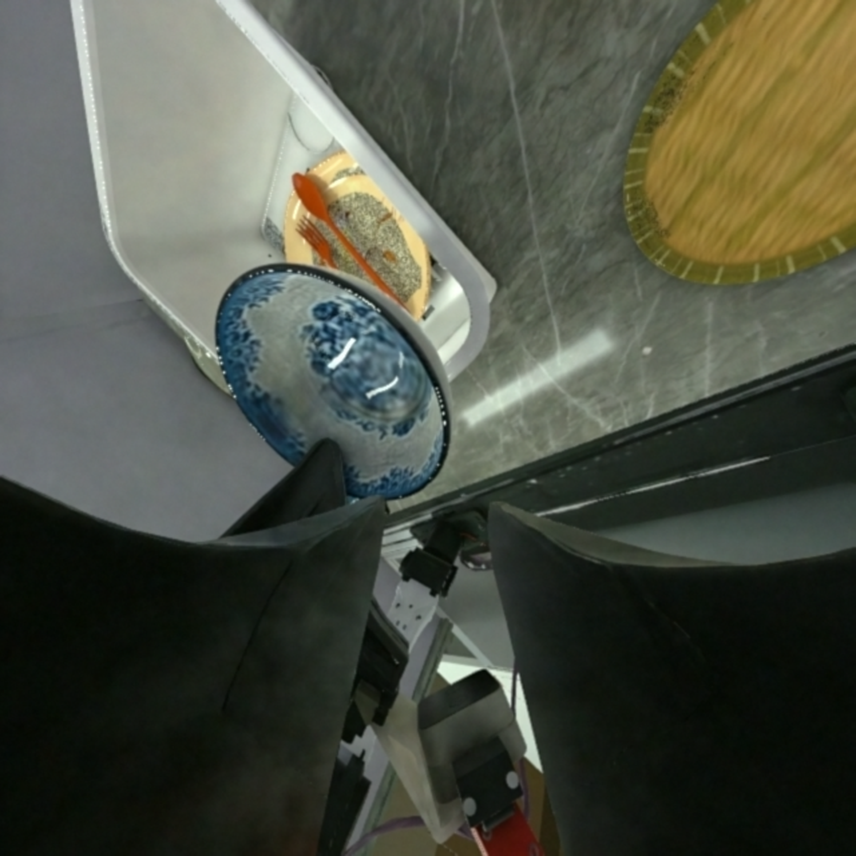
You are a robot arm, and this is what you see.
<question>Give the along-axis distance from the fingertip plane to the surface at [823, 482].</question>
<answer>Approximately 14.0cm.</answer>
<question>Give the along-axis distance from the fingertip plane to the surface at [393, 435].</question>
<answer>Approximately 7.7cm.</answer>
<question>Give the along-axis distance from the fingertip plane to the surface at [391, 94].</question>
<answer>Approximately 34.6cm.</answer>
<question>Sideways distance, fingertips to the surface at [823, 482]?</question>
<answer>38.7cm to the right.</answer>
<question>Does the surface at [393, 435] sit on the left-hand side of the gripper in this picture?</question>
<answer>Yes.</answer>
